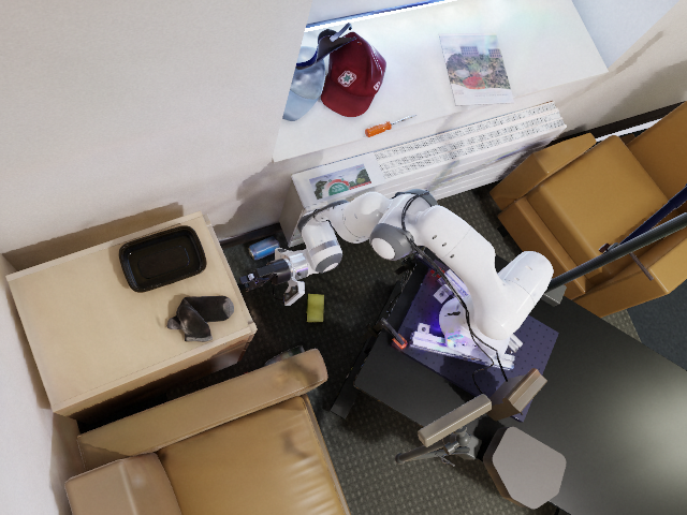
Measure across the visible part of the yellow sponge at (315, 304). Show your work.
Physical span ≈ 11.9 cm
Edges: (314, 322), (316, 294)
Apparent span = sqrt((316 - 314)^2 + (322 - 294)^2) = 28 px
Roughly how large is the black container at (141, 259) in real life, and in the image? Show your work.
Physical span ≈ 22.4 cm
Edges: (123, 271), (201, 245)
Apparent span = sqrt((201 - 123)^2 + (271 - 245)^2) = 82 px
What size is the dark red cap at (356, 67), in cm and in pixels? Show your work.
Physical span ≈ 23.7 cm
Edges: (332, 110), (370, 43)
Apparent span = sqrt((370 - 332)^2 + (110 - 43)^2) = 77 px
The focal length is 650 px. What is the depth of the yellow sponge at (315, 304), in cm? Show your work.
Depth = focal length * physical span / apparent span = 650 * 11.9 / 28 = 276.2 cm
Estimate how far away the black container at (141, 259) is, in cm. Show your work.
Depth = focal length * physical span / apparent span = 650 * 22.4 / 82 = 177.6 cm
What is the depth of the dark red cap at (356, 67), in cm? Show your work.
Depth = focal length * physical span / apparent span = 650 * 23.7 / 77 = 200.1 cm
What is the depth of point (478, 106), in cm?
220.2
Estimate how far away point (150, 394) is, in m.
2.227
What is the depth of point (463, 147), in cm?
233.6
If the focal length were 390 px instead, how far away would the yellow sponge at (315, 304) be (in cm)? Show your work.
Depth = focal length * physical span / apparent span = 390 * 11.9 / 28 = 165.8 cm
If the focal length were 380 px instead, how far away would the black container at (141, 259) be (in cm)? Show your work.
Depth = focal length * physical span / apparent span = 380 * 22.4 / 82 = 103.8 cm
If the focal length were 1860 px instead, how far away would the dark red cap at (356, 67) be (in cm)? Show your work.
Depth = focal length * physical span / apparent span = 1860 * 23.7 / 77 = 572.5 cm
